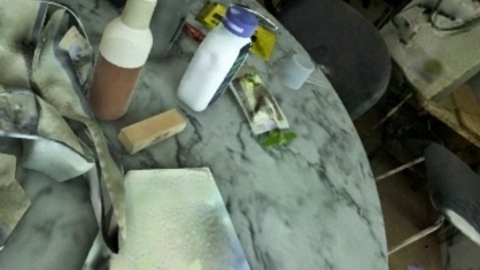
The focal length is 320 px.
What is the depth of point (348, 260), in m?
0.366
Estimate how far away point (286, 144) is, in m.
0.464
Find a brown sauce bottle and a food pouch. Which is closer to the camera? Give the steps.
Brown sauce bottle: at (120, 38), depth ~ 28.8 cm
Food pouch: at (258, 106), depth ~ 46.3 cm
Compare the depths: 28.8 < 46.3
Closer: brown sauce bottle
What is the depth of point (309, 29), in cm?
102.9
